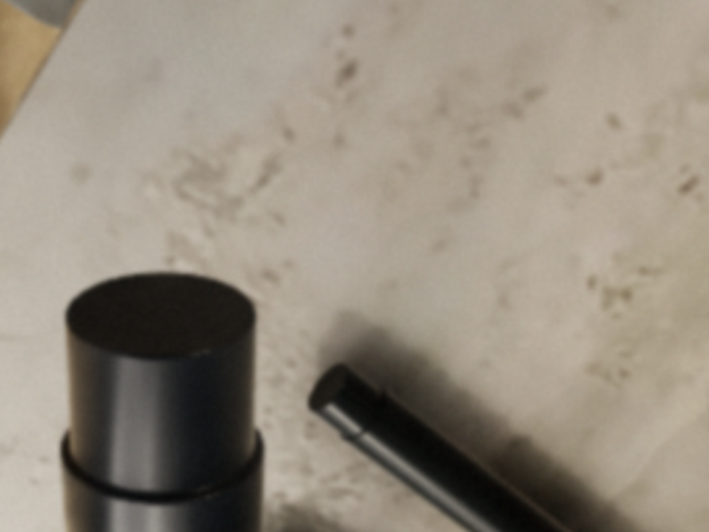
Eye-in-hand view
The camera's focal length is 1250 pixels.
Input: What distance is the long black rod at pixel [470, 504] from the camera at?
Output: approximately 33.9 centimetres
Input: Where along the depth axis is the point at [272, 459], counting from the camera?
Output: approximately 34.7 centimetres
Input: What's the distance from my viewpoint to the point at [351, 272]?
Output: approximately 32.6 centimetres
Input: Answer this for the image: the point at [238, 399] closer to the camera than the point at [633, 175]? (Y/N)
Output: Y
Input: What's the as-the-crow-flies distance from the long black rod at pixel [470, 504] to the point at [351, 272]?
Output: approximately 7.1 centimetres
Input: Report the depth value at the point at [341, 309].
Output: approximately 33.0 centimetres
